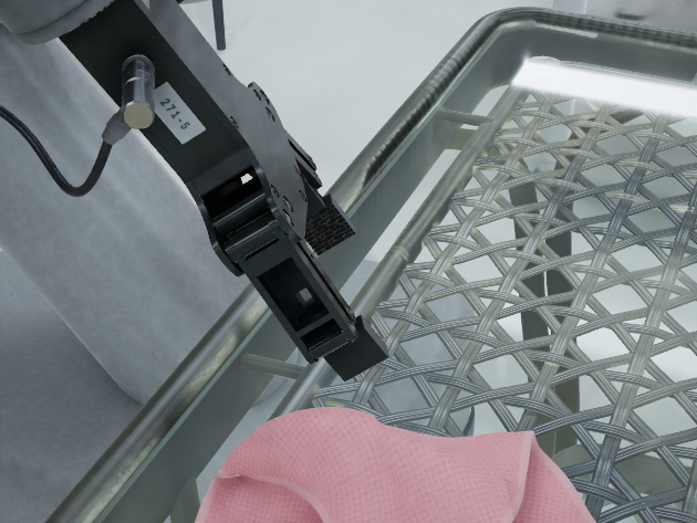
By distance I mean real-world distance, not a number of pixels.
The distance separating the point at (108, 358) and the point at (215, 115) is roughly 0.764 m.
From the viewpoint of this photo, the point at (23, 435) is 1.060 m away.
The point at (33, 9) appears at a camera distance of 0.306 m.
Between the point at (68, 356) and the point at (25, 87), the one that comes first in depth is the point at (25, 87).
